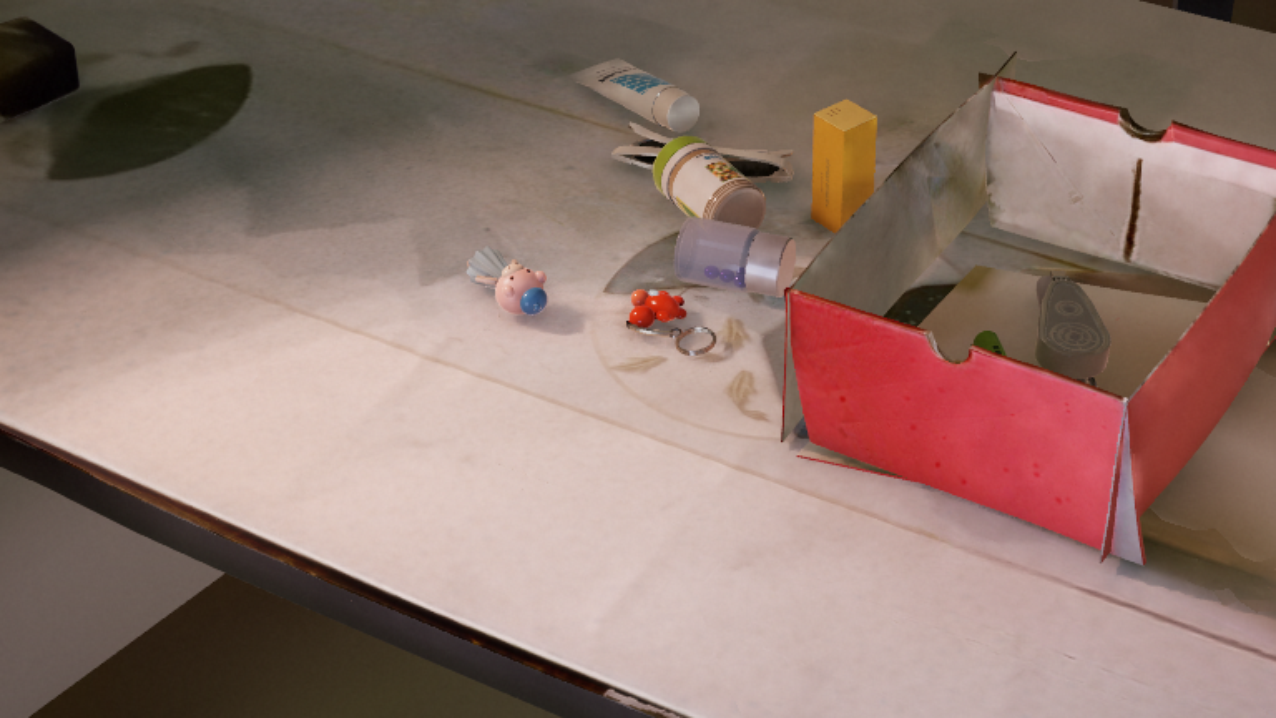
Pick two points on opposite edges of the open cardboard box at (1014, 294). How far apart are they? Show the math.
Real size ≈ 24.6 cm
Edge pixels: (839, 228), (1244, 382)
Size in pixels = √((1244 - 839)² + (382 - 228)²) = 433 px
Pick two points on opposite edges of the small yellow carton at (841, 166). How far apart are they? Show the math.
Real size ≈ 4.0 cm
Edge pixels: (812, 165), (875, 168)
Size in pixels = √((875 - 812)² + (168 - 165)²) = 63 px
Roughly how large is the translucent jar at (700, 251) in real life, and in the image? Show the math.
Real size ≈ 4.7 cm
Edge pixels: (674, 246), (747, 260)
Size in pixels = √((747 - 674)² + (260 - 246)²) = 74 px
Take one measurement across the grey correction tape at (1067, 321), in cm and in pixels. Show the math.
Real size ≈ 4.0 cm
Edge pixels: (1038, 319), (1108, 331)
Size in pixels = √((1108 - 1038)² + (331 - 319)²) = 71 px
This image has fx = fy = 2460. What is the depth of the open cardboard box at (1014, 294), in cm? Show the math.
Depth = focal length × real size / size in pixels = 2460 × 24.6 / 433 = 139.8 cm
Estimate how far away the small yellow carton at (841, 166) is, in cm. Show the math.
Depth = focal length × real size / size in pixels = 2460 × 4.0 / 63 = 156.2 cm
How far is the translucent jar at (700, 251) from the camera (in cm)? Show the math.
Depth = focal length × real size / size in pixels = 2460 × 4.7 / 74 = 156.2 cm
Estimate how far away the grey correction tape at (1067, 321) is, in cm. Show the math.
Depth = focal length × real size / size in pixels = 2460 × 4.0 / 71 = 138.6 cm
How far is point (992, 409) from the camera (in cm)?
130.8
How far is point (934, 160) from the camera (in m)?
1.48
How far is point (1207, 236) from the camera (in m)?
1.49
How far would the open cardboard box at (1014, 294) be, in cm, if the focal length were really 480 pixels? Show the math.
Depth = focal length × real size / size in pixels = 480 × 24.6 / 433 = 27.3 cm
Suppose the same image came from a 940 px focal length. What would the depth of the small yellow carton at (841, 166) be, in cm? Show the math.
Depth = focal length × real size / size in pixels = 940 × 4.0 / 63 = 59.7 cm
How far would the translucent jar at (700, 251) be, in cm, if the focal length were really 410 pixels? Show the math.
Depth = focal length × real size / size in pixels = 410 × 4.7 / 74 = 26.0 cm
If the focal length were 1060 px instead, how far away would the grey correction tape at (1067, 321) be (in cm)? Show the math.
Depth = focal length × real size / size in pixels = 1060 × 4.0 / 71 = 59.7 cm
